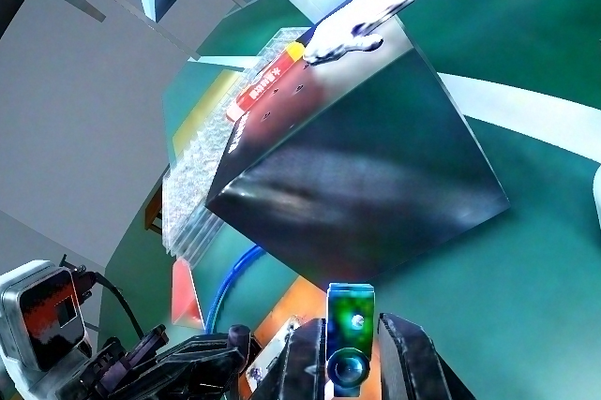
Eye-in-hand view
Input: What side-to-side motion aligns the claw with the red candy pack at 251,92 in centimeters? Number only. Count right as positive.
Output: -6.6
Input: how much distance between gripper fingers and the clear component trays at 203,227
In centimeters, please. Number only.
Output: 44.7
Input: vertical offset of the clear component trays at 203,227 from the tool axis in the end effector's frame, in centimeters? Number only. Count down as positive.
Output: 11.7
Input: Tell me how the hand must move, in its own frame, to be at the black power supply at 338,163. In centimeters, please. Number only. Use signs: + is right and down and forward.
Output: (-0.2, -2.7, 9.6)
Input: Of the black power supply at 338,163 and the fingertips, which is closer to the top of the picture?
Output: the black power supply at 338,163
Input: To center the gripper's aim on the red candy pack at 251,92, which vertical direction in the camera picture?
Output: up
